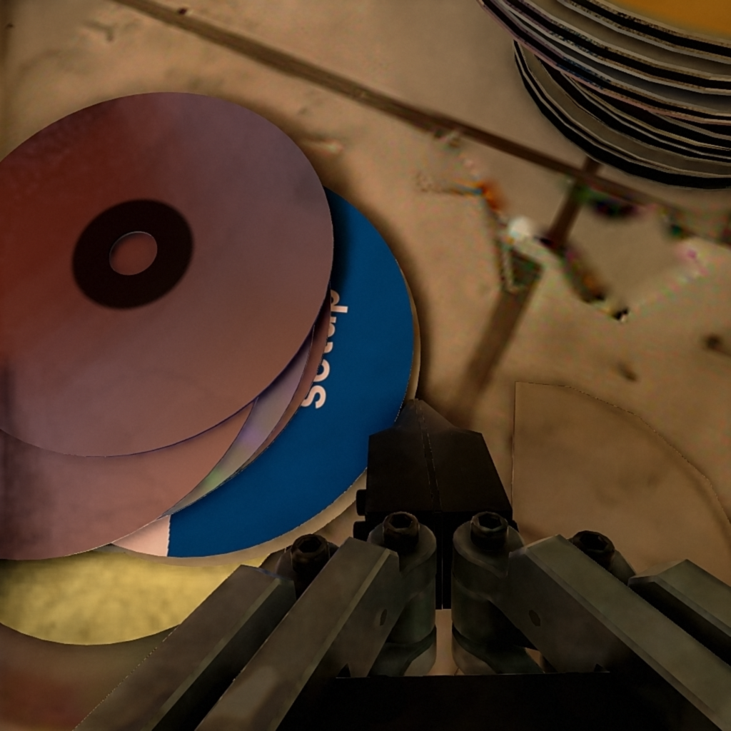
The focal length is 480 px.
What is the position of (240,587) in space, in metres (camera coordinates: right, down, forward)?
(-0.014, 0.025, 0.053)

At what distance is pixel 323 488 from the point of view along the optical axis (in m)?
0.125

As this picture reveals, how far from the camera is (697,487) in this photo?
12.6 centimetres

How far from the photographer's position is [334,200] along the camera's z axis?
0.151 m

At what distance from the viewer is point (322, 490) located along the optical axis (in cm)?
12.5

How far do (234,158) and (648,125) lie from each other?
0.120m

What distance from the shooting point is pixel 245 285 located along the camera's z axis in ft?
0.450

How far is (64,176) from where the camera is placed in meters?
0.152

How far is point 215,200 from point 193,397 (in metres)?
0.061

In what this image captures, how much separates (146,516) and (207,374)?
1.53 inches

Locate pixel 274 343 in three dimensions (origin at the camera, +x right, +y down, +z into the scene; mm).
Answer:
(-25, -6, 132)

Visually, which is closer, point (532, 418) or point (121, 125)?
point (532, 418)

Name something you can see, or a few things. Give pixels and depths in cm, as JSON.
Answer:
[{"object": "disc", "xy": [244, 450], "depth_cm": 12.6}]

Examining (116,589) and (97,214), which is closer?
(116,589)

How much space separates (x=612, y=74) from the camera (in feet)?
0.340

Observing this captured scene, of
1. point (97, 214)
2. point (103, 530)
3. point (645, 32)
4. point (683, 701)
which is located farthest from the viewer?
point (97, 214)

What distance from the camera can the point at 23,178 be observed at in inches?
6.02

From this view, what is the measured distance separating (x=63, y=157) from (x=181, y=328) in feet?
0.247
